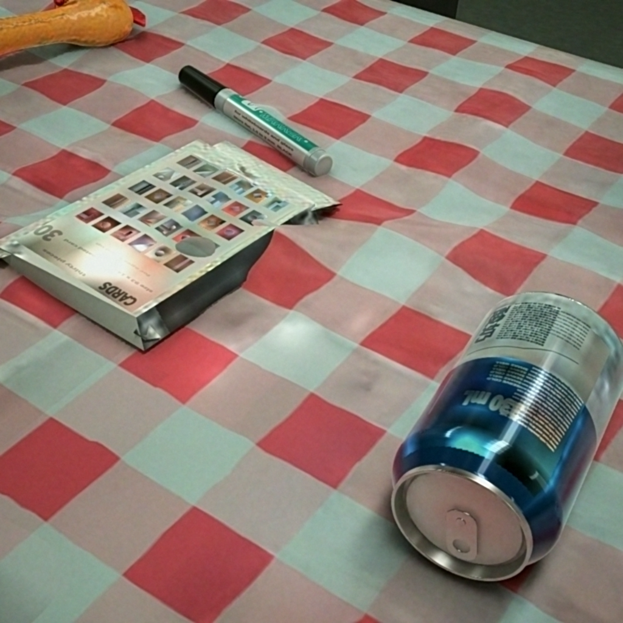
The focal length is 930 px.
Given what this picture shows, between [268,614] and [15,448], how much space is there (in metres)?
0.131

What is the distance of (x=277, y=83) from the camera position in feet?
2.135

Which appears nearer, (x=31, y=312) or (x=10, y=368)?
(x=10, y=368)

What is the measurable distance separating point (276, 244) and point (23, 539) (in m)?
0.206

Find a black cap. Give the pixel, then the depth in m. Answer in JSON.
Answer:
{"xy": [207, 85], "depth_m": 0.612}

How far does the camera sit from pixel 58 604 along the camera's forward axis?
32.9 cm

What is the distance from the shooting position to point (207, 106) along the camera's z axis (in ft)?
2.014

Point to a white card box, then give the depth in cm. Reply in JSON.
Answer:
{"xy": [143, 286], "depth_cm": 44.9}

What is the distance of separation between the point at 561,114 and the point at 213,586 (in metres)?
0.435

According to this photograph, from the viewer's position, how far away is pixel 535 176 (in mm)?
574

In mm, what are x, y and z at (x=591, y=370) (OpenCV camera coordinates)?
(107, 23, 355)

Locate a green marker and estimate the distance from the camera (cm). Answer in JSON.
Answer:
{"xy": [226, 101], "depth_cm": 59.8}

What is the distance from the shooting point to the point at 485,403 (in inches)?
12.98

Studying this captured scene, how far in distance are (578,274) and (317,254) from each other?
13.7cm

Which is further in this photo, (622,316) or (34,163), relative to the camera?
(34,163)

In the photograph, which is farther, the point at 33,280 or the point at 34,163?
the point at 34,163

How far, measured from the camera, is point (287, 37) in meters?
0.709

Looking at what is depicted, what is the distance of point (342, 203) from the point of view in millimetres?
532

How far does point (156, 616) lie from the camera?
326 millimetres

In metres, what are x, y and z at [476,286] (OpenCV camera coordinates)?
(0.086, -0.013, 0.485)
